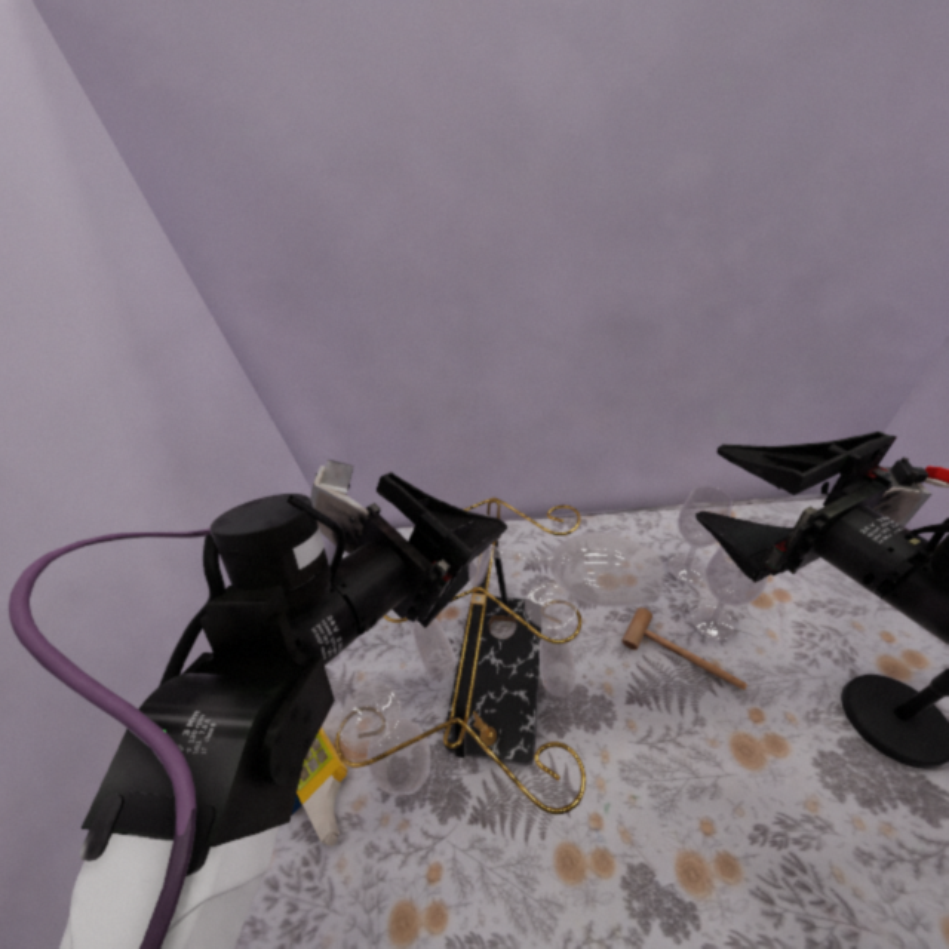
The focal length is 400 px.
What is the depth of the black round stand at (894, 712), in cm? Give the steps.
Real size ≈ 11.3 cm
Edges: (894, 679), (894, 760)
Apparent size = 760 - 679 = 81 px
Depth = focal length · real size / apparent size = 400 · 11.3 / 81 = 55.8 cm
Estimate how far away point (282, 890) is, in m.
0.525
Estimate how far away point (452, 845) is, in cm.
53.3
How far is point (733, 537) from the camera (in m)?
0.422
